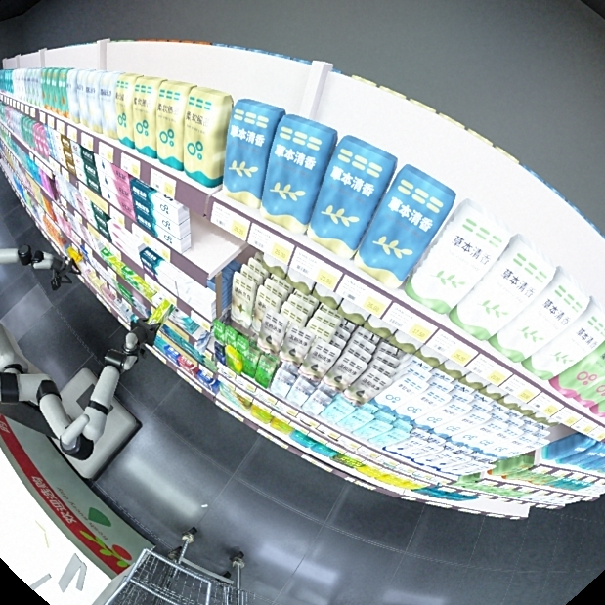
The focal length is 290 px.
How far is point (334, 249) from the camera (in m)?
0.480
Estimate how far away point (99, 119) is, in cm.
57.2
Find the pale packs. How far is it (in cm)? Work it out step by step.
Position in the image: (305, 391)
Endpoints: (276, 371), (330, 402)
Apparent size = sqrt((330 - 276)^2 + (402 - 371)^2) = 62 px
Physical size: about 19.9 cm
Depth = focal length * physical size / apparent size = 290 * 19.9 / 62 = 93.1 cm
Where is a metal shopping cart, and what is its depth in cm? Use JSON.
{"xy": [170, 568], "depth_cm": 75.2}
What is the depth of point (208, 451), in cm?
133.1
